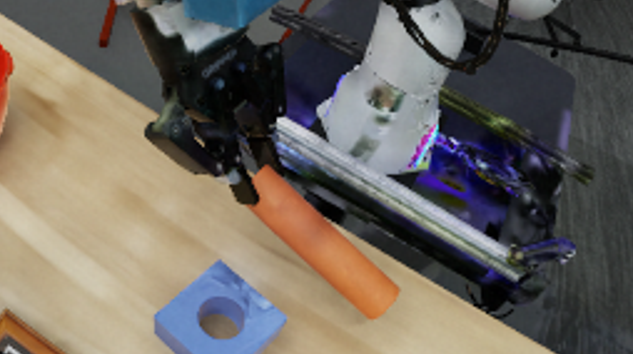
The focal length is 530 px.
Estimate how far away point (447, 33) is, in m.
0.579
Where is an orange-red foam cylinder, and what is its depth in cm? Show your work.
Position in the image: (342, 275)
Edge pixels: (251, 181), (388, 308)
Apparent span = sqrt((388 - 251)**2 + (308 - 181)**2) = 187 px
Real span ~ 14.8 cm
Distance = focal length * real span / apparent span = 530 * 14.8 / 187 = 41.9 cm
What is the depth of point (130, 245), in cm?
45.0
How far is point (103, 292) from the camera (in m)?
0.415
